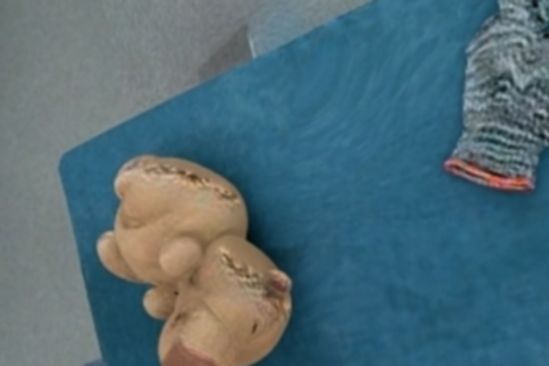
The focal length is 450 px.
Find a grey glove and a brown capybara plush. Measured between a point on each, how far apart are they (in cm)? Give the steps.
Grey glove: pixel (519, 116), depth ~ 37.3 cm
Brown capybara plush: pixel (194, 250), depth ~ 39.8 cm
Offset in the image plane ~ 30.0 cm
Depth offset = 39.8 - 37.3 = 2.5 cm
Distance = sqrt(offset in the image plane**2 + depth offset**2) = sqrt(30.0**2 + 2.5**2) = 30.1 cm
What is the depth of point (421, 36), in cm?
41.1
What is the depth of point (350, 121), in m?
0.444
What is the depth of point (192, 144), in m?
0.525
